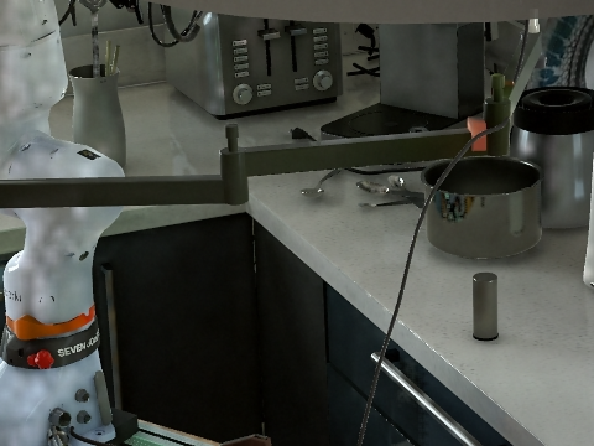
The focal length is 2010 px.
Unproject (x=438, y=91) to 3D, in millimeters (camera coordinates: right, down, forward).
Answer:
(232, -216, 3292)

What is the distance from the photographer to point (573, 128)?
285.1cm

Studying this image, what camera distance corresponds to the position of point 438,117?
329.8 cm

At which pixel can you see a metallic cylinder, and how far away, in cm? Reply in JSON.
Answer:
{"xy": [489, 312], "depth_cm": 252.3}

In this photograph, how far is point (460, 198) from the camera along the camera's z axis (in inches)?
108.27

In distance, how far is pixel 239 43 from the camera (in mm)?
3410

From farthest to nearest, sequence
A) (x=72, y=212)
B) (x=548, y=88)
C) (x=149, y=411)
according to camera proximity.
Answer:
(x=149, y=411), (x=548, y=88), (x=72, y=212)

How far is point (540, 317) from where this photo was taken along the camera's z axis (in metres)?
2.60

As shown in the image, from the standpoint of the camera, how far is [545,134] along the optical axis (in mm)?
2859

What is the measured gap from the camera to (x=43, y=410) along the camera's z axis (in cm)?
252.0

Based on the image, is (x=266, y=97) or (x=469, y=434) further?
(x=266, y=97)

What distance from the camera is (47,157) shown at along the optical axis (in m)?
2.45

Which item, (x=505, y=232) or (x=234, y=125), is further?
(x=505, y=232)

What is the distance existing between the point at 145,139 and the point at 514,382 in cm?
113.4

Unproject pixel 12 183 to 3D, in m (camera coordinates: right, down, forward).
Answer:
(-0.278, -0.038, 1.965)

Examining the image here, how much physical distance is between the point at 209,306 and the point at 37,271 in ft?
2.30

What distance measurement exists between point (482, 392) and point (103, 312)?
87.7 centimetres

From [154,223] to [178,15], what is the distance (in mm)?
568
